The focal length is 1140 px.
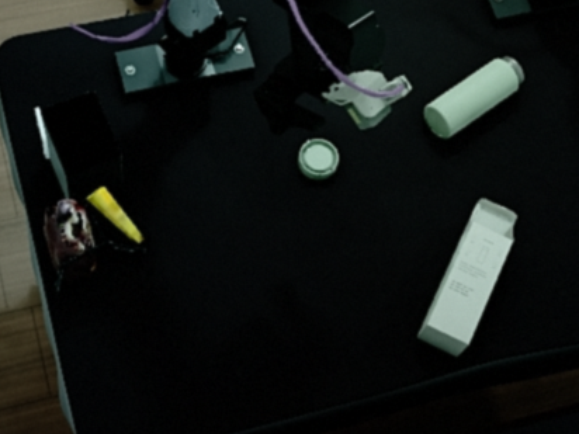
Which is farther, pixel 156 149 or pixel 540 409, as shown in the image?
pixel 540 409

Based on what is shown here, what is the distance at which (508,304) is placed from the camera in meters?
1.712

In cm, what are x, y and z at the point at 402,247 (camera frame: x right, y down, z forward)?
(17.0, 4.7, 172.6)

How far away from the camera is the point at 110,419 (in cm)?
157.4

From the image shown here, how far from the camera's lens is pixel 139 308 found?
1640 millimetres

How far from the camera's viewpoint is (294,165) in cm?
175.7

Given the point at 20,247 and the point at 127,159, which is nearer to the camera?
the point at 127,159

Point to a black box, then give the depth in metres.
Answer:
(69, 131), 1.582 metres

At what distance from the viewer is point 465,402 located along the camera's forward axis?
2422 mm

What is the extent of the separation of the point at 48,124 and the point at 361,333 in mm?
542

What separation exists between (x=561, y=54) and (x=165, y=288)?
768 millimetres

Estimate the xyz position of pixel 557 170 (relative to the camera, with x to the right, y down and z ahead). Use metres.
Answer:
(0.420, -0.073, 1.808)

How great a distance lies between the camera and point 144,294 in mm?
1649

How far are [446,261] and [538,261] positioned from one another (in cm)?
14.4

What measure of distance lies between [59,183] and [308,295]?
1.338 feet

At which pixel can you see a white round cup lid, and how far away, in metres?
(325, 160), 1.746 metres

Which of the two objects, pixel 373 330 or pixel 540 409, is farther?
pixel 540 409

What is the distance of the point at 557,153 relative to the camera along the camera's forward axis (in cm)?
182.0

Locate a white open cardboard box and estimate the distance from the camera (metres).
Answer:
(465, 297), 1.635 metres

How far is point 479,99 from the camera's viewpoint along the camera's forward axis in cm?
177.5
